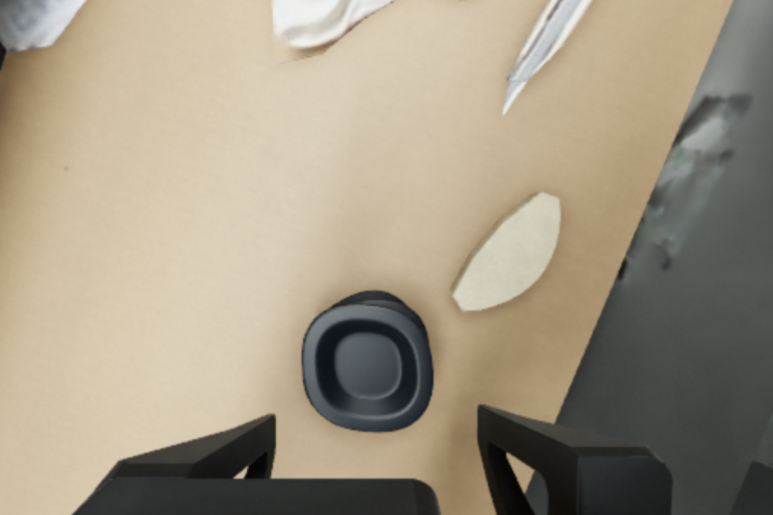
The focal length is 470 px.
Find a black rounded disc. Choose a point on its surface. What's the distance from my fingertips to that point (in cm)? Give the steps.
Where the fingertips would meet: at (376, 426), depth ~ 17.2 cm
Black rounded disc: at (385, 347), depth ~ 22.5 cm
Ahead = object depth - fingertip depth = 22.5 - 17.2 = 5.3 cm
Right of the fingertips ~ 0.6 cm
Down from the fingertips ~ -1.2 cm
Straight-line distance = sqrt(ahead**2 + right**2 + down**2) = sqrt(5.3**2 + 0.6**2 + (-1.2)**2) = 5.5 cm
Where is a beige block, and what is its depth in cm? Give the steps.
Pixel: (516, 238)
Edges: (459, 307), (560, 206)
Size in pixels = sqrt((560 - 459)**2 + (307 - 206)**2) = 143 px
True size ~ 6.9 cm
Distance = focal length * true size / size in pixels = 470 * 6.9 / 143 = 22.7 cm
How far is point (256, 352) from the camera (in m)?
0.242
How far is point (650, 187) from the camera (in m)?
0.233
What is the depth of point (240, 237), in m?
0.237
